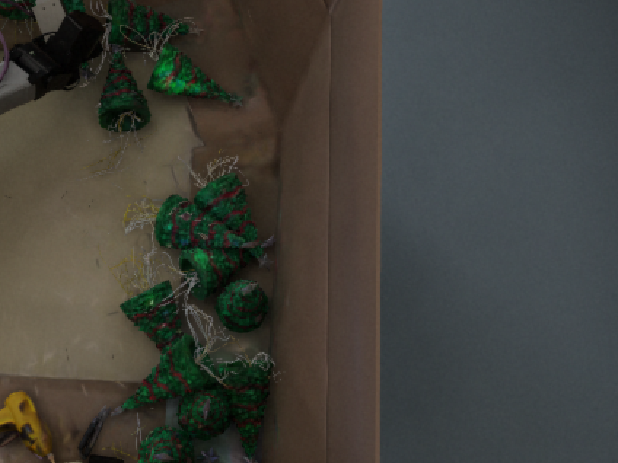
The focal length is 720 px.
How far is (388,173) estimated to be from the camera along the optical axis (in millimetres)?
2317

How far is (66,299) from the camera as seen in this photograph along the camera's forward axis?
1.364 meters

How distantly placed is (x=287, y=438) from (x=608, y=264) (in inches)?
62.75

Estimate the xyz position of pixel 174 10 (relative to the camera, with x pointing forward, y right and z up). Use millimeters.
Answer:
(1553, -291, 478)

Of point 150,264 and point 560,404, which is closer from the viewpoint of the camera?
point 150,264

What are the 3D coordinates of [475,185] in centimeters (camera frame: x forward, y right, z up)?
(235.4, 55.2, 15.2)

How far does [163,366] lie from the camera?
4.168 ft

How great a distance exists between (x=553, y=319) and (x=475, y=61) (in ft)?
3.015

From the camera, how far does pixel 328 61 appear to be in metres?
1.101

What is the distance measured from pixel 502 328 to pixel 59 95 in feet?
4.830

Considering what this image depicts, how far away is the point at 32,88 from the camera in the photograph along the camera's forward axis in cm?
117.0

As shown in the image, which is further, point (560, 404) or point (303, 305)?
point (560, 404)

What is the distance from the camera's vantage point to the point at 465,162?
237.1cm

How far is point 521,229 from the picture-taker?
2336 millimetres

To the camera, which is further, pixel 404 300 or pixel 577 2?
pixel 577 2

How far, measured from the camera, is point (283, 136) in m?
1.491

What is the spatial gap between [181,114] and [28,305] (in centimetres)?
48.6
